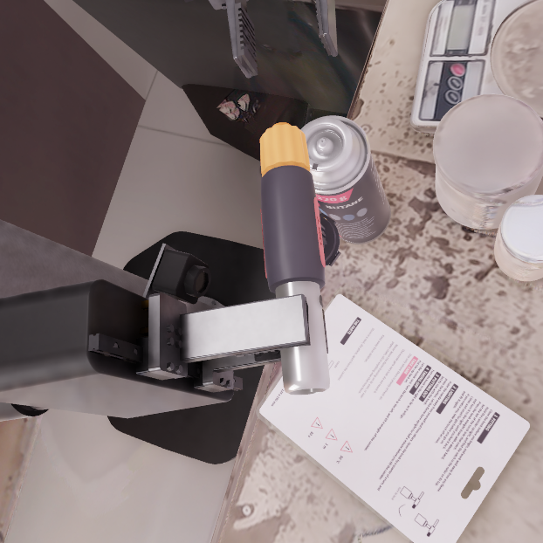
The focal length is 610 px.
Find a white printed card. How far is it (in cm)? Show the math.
Position in the image: (390, 432)
Edges: (346, 489), (436, 358)
Span in the image = sqrt((436 - 346)**2 + (489 - 358)**2) = 159 px
True span ~ 14.1 cm
Distance = focal length * true span / span in the image = 610 * 14.1 / 159 = 54.1 cm
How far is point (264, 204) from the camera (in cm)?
32.0
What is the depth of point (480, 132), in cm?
49.8
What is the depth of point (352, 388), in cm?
56.3
